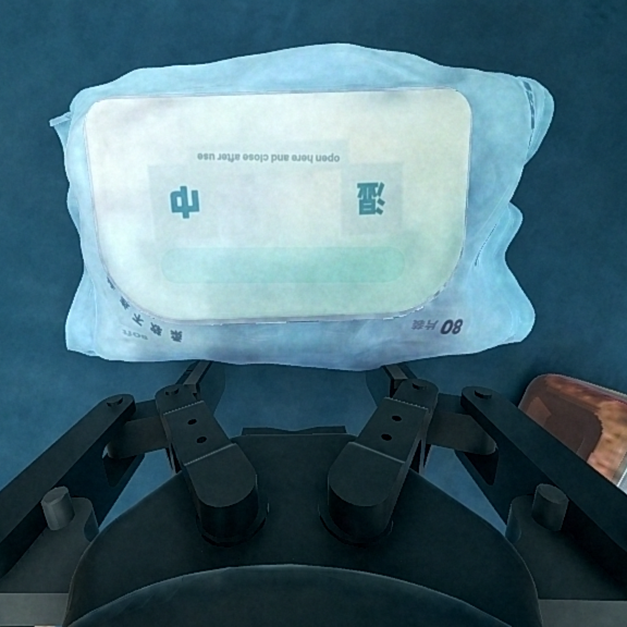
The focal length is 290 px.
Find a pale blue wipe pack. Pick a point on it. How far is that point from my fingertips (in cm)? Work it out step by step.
Where the fingertips would meet: pixel (294, 365), depth ≈ 15.4 cm
Pale blue wipe pack: pixel (242, 195), depth ≈ 8.8 cm
Ahead = object depth − fingertip depth = 8.8 − 15.4 = -6.6 cm
Right of the fingertips ≈ -1.8 cm
Down from the fingertips ≈ -6.2 cm
Straight-line distance = √(ahead² + right² + down²) = √((-6.6)² + (-1.8)² + (-6.2)²) = 9.2 cm
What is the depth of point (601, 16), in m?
0.143
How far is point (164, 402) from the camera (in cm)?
10.2
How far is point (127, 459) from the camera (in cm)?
10.3
